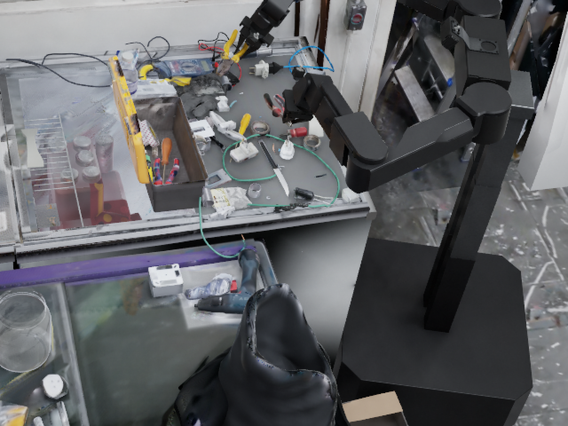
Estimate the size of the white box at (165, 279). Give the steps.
True span ≈ 8.1 cm
Opposite edges: (149, 282), (181, 278)
Span in pixels = √((181 − 149)² + (282 − 278)²) = 32 px
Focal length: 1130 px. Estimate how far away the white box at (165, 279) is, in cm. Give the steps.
Depth = focal length × true span / span in pixels = 1130 × 8.1 / 32 = 286.0 cm
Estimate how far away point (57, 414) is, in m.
2.520
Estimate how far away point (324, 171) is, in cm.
311.5
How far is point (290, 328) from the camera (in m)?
2.532
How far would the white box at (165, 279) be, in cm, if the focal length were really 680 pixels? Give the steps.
Depth = focal length × true span / span in pixels = 680 × 8.1 / 32 = 172.1 cm
